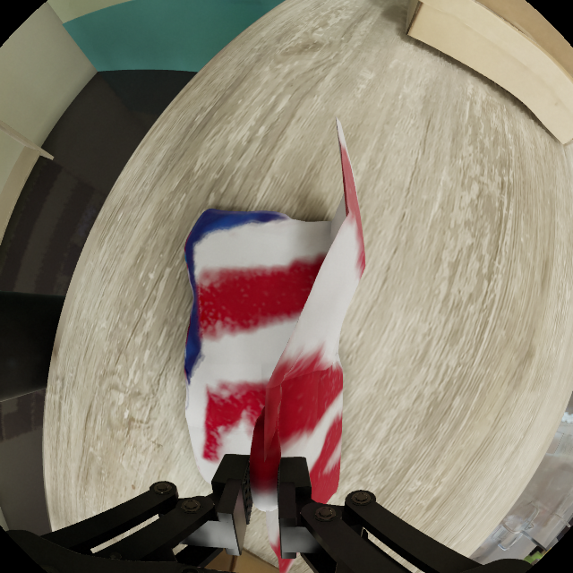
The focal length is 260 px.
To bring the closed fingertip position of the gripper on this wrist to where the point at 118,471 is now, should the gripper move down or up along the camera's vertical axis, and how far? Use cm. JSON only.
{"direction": "down", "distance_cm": 12.4}

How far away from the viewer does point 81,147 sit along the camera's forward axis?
3.739 ft

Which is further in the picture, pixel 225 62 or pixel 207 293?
pixel 225 62

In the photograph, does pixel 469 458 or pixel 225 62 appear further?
pixel 225 62

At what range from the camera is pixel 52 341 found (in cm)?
20.9

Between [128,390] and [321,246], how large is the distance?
0.651 ft

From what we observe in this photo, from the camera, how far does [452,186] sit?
0.191 metres

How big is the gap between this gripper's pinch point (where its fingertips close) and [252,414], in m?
0.101

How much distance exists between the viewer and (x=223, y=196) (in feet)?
0.625

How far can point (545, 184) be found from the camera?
0.194 metres

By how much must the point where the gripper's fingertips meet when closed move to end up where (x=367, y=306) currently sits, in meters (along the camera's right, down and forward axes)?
(0.067, -0.047, 0.110)

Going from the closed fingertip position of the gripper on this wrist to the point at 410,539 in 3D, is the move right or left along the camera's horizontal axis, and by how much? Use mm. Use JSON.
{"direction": "right", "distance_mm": 31}

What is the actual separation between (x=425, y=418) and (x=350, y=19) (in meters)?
0.492

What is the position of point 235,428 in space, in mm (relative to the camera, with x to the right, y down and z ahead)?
(-38, 105, 169)

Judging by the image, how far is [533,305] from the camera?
7.18 inches

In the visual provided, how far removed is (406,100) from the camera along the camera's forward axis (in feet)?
0.653

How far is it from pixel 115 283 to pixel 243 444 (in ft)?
0.551

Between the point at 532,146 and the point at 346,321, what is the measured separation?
368mm

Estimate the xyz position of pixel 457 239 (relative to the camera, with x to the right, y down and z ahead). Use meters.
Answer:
(0.150, -0.041, 0.188)

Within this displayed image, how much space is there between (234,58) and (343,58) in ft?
0.403

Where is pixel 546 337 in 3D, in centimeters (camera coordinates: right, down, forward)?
(29.4, 5.7, 18.0)

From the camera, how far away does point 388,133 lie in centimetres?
19.5

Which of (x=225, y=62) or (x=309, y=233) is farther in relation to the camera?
(x=225, y=62)

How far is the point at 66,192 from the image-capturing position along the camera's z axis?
1.112 meters

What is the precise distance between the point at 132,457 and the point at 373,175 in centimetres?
33.4
